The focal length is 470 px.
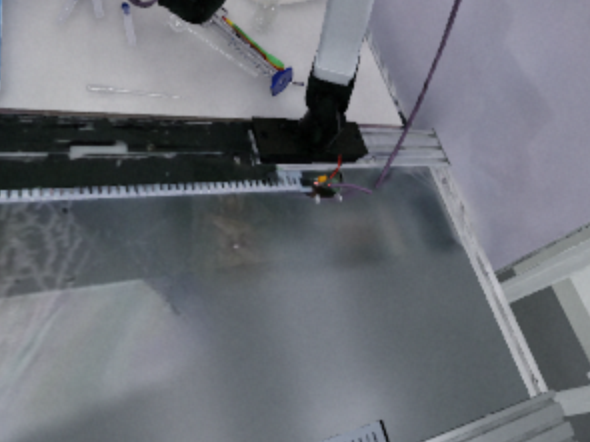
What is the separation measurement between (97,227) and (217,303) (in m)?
0.17

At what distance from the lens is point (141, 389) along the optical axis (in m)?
0.52

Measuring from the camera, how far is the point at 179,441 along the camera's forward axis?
51.0 cm

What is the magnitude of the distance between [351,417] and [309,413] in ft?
0.19

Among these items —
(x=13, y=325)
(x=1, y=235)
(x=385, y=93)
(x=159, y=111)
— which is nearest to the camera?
(x=13, y=325)

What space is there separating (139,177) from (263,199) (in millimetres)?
175

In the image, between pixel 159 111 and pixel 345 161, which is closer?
pixel 159 111

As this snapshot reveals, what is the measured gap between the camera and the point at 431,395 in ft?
2.15

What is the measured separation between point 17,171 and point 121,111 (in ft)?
0.55

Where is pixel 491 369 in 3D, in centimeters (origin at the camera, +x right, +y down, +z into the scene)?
(30.4, 22.7, 71.6)

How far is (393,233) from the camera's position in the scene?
2.521 ft

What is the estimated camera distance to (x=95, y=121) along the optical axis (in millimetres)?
655

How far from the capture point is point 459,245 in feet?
2.67

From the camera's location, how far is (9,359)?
1.599 feet

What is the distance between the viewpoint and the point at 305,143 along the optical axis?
2.427ft

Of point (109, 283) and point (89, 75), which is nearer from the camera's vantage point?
point (109, 283)

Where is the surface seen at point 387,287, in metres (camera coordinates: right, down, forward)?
(0.142, 0.100, 0.712)

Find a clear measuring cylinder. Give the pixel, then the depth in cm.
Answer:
(279,81), 78.9 cm
